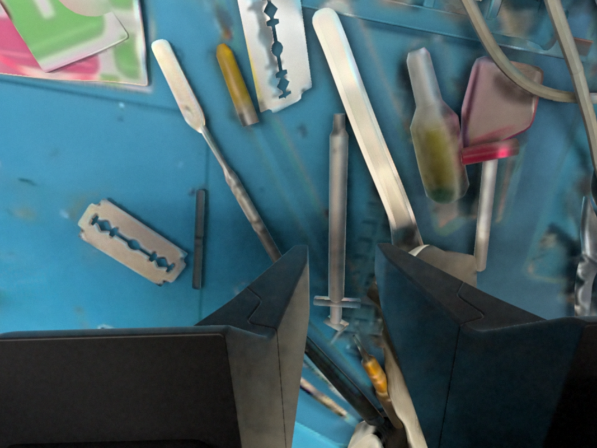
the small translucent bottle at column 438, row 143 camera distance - 4.5 in.
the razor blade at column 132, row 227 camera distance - 5.6 in.
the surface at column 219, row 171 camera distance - 5.3 in.
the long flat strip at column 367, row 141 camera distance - 4.7 in.
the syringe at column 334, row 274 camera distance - 5.6 in.
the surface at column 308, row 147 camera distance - 5.1 in.
